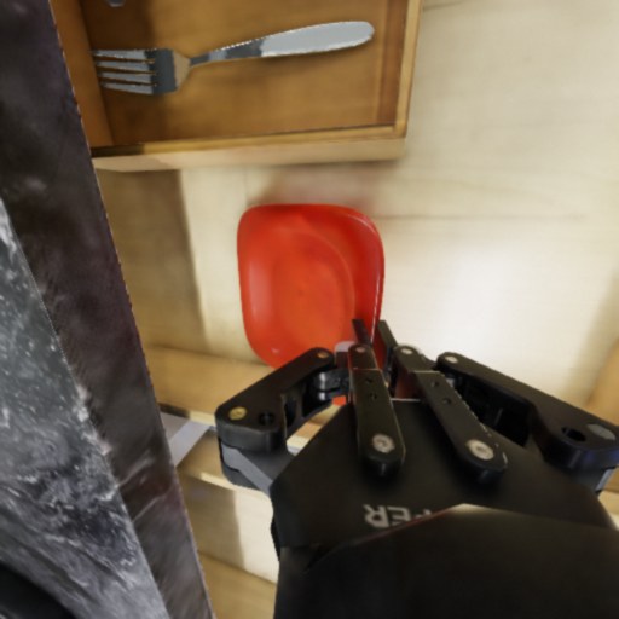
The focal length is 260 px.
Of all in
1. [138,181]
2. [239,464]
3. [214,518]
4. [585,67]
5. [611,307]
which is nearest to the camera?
[239,464]

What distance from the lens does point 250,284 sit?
24.5 centimetres

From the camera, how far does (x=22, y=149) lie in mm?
97

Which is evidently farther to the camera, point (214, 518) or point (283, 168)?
point (214, 518)

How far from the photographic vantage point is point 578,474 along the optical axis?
0.08 metres

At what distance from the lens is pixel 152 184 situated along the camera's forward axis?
24.6 centimetres

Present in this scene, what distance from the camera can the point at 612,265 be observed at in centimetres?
16.9

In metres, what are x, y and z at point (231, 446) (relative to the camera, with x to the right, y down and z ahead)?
(-0.025, 0.044, 0.082)

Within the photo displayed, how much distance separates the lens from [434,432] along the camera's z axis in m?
0.08

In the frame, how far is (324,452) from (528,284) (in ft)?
0.65

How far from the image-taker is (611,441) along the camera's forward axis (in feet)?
0.25

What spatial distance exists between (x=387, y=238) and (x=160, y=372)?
0.26 metres

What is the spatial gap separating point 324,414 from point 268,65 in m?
0.26

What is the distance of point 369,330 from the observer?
163mm

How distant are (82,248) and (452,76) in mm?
227

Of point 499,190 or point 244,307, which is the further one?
point 244,307

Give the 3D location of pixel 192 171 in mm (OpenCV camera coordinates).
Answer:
(-103, -122, 230)
